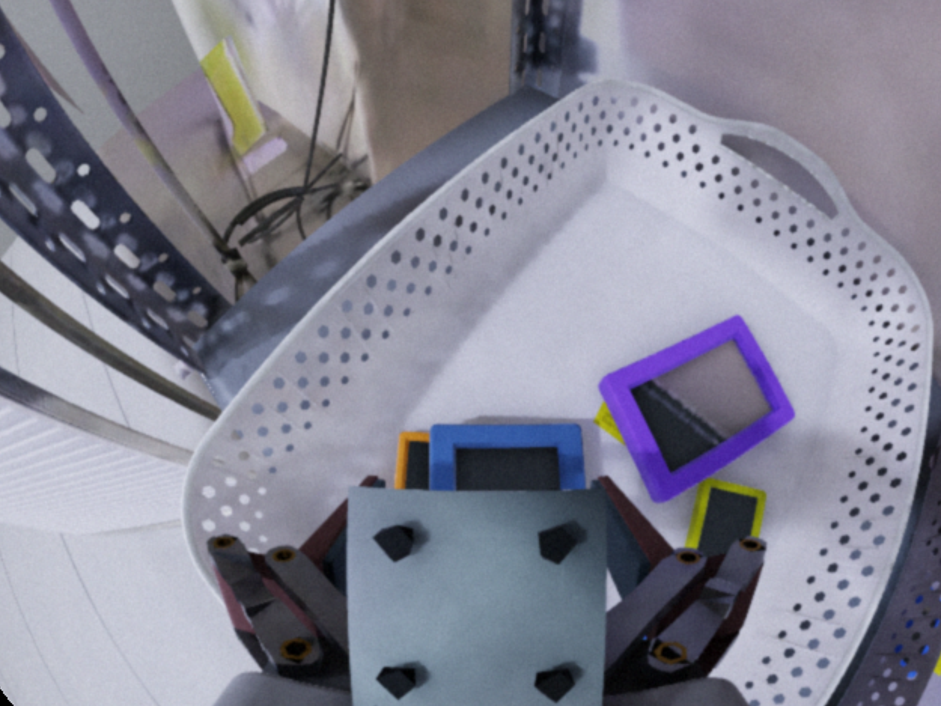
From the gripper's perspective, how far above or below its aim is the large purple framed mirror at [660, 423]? Moving 1.7 cm up aligns it.
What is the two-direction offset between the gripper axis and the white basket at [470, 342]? Go 1.0 cm to the left and 5.6 cm up.
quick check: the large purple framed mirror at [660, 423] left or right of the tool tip Right, no doubt.
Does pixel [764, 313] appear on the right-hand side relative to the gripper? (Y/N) Y
